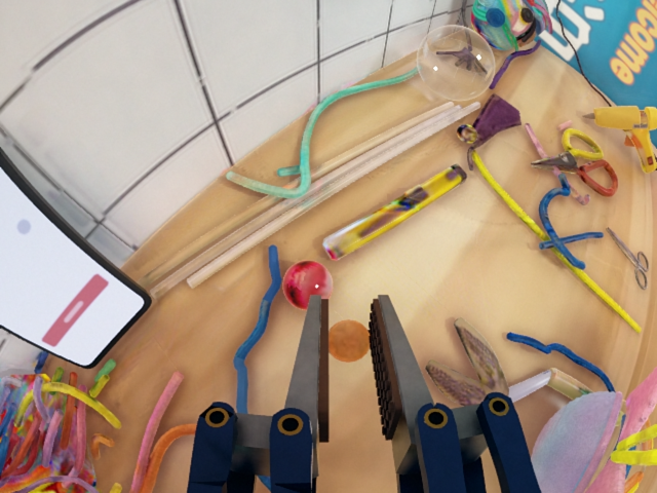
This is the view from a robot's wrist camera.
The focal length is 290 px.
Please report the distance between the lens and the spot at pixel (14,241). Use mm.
82 mm
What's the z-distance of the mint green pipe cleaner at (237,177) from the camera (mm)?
199 mm
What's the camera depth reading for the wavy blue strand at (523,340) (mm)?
162 mm
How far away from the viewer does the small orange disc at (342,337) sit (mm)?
118 mm
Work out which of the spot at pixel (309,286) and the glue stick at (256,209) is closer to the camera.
The spot at pixel (309,286)
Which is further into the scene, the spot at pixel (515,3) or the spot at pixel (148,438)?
The spot at pixel (515,3)
